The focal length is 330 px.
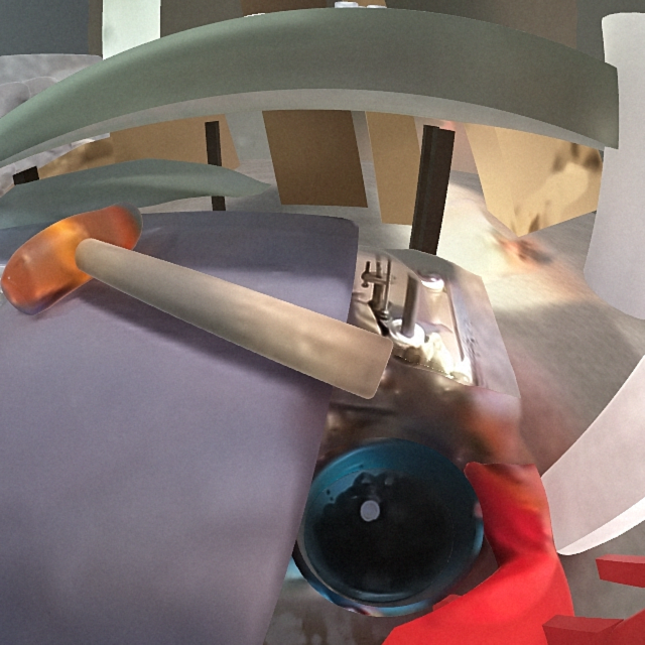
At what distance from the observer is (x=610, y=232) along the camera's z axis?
0.14 metres

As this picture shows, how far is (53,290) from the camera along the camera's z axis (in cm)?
19.1

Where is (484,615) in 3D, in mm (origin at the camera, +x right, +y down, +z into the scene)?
(176, 318, 226)

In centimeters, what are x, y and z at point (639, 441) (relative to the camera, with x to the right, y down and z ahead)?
(42.5, 16.0, 27.5)

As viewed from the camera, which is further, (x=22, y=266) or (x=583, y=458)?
(x=583, y=458)

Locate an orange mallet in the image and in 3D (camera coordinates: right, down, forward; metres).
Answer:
[102, 236], at (-0.178, -0.070, 0.220)

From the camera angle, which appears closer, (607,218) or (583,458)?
(607,218)

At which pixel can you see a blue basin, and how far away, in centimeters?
(355, 549), 39.1 centimeters

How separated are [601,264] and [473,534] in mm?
392

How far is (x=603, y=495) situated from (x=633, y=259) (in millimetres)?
428

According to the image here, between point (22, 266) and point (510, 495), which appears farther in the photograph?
point (510, 495)

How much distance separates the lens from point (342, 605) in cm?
29.0

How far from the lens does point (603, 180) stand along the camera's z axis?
140mm

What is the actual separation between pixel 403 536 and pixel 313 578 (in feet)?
0.51

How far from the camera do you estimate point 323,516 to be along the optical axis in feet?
1.44

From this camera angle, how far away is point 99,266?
186 millimetres

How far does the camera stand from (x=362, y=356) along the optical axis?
13.7 cm

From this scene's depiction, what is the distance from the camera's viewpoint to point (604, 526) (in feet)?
1.02

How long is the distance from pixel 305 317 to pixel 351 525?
410 millimetres
